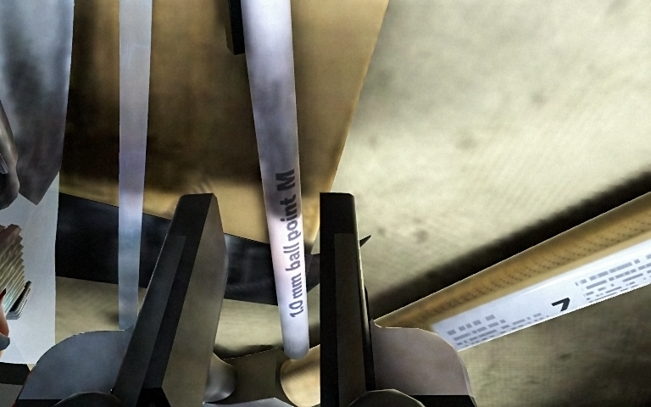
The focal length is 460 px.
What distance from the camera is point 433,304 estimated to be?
0.152 metres

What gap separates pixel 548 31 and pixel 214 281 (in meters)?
0.088

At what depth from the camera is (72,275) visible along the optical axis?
0.129 m

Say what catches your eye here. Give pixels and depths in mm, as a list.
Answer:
- white ballpoint pen [275, 67]: 78 mm
- white zip tie [130, 83]: 87 mm

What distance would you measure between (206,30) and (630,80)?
0.319ft

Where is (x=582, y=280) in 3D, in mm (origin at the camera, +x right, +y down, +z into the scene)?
(72, 22, 130)

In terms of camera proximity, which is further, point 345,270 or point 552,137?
point 552,137

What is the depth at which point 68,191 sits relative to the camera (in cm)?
10.9

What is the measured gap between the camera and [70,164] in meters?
0.103

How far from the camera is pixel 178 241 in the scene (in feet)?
0.240

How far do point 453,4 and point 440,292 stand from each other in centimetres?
9.2

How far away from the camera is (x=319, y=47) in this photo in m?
0.084

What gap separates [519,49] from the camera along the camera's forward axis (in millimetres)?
105

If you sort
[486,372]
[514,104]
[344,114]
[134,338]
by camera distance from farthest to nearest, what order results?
[486,372] > [514,104] > [344,114] > [134,338]

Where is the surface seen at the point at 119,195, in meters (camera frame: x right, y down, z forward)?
(-0.048, -0.002, 0.107)

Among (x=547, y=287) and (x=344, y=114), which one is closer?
(x=344, y=114)

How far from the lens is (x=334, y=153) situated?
0.330 feet

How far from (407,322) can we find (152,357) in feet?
0.362
